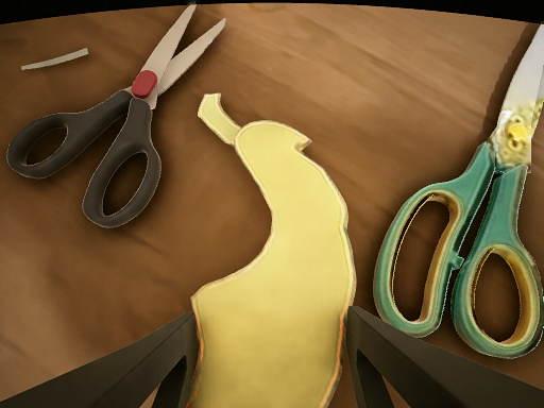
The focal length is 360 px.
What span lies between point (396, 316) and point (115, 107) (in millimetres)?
162

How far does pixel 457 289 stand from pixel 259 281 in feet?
0.298

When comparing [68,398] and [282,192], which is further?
[282,192]

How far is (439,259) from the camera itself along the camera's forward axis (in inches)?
6.21

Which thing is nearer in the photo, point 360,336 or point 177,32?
point 360,336

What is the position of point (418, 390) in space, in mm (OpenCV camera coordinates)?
(27, 35, 68)

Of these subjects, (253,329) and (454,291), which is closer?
(253,329)

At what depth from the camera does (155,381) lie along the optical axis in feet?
0.278

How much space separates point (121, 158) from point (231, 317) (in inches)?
3.89

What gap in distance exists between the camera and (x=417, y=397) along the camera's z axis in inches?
2.69

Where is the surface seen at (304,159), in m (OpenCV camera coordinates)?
(0.013, -0.017, 0.139)

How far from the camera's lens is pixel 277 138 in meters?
0.143

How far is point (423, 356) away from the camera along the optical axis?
0.073 meters

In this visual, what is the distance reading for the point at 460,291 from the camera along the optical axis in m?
0.154

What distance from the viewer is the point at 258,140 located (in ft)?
0.471

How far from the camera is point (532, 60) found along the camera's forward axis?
192 mm

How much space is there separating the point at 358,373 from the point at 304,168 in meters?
0.072
